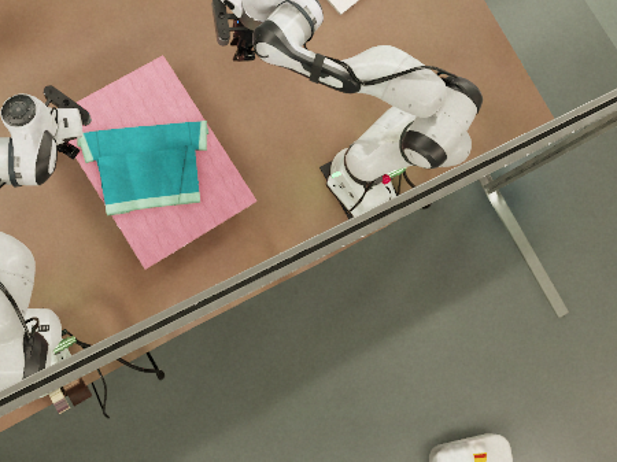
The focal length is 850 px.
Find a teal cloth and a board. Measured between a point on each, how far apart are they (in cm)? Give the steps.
Teal cloth: at (170, 161), depth ≈ 234.5 cm
Board: at (217, 199), depth ≈ 235.5 cm
Gap in the image plane ≈ 16.6 cm
Depth gap = 235.5 − 234.5 = 1.0 cm
Straight-line distance = √(gap in the image plane² + depth gap²) = √(16.6² + 1.0²) = 16.6 cm
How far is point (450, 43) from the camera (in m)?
2.678
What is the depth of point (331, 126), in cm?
255.7
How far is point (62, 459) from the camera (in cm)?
291.1
